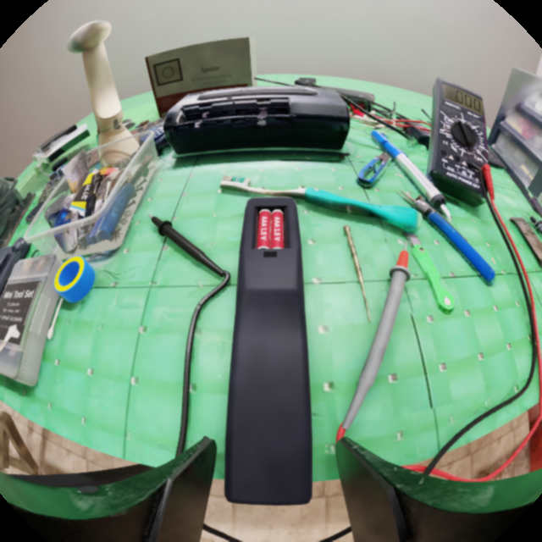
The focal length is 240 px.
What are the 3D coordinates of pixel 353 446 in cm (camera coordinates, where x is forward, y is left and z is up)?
(8.1, -3.6, -7.6)

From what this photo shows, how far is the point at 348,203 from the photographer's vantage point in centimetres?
20.3

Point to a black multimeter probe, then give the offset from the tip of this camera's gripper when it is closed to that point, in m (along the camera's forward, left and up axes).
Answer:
[192, 251], offset (0.086, 0.063, 0.096)

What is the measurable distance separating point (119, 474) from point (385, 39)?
1.475m

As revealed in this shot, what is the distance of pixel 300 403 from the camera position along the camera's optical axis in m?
0.114

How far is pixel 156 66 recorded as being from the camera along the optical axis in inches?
12.34

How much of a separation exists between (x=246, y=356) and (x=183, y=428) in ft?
0.194

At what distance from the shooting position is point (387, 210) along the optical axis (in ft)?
0.639

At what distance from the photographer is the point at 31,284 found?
0.147 metres

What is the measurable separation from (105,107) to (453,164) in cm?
45.8

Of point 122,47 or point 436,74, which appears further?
point 436,74

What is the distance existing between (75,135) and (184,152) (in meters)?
0.301

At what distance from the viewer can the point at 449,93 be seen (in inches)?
8.27

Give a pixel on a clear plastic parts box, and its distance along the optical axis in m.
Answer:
(67, 240), 0.170 m

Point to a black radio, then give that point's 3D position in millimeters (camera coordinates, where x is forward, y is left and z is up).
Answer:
[309,114], at (237, -45, 181)

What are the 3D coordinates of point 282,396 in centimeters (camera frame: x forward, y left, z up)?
(11.7, -0.6, -6.7)

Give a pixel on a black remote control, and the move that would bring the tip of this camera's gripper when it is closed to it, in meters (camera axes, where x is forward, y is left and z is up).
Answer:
[262, 443], offset (0.006, 0.006, -0.007)

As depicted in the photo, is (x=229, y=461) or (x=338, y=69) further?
(x=338, y=69)

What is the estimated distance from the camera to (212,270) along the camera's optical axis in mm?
178

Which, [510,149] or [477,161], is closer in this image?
[477,161]

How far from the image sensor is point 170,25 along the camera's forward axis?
0.497 meters
